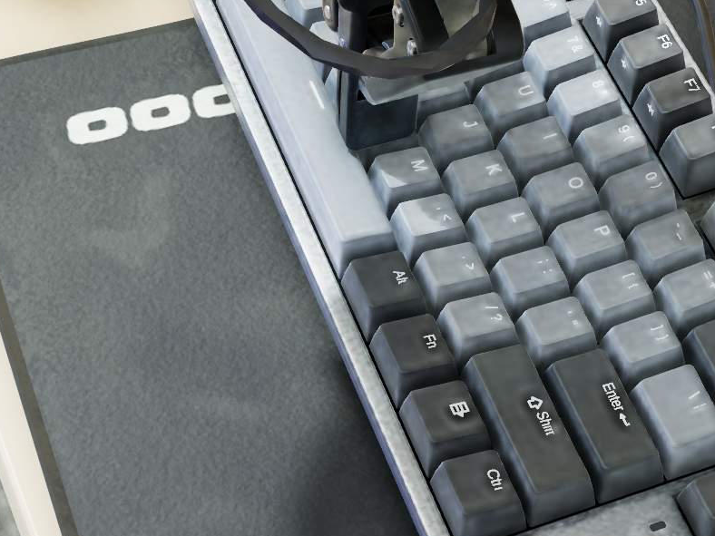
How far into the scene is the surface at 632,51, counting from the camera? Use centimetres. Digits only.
69.0
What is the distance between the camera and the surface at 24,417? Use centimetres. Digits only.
65.5
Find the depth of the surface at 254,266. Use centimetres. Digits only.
68.5
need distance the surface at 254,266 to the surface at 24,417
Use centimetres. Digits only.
8.1
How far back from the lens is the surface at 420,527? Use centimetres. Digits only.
61.2
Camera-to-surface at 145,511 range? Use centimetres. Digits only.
63.1
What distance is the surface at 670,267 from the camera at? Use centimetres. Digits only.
64.4
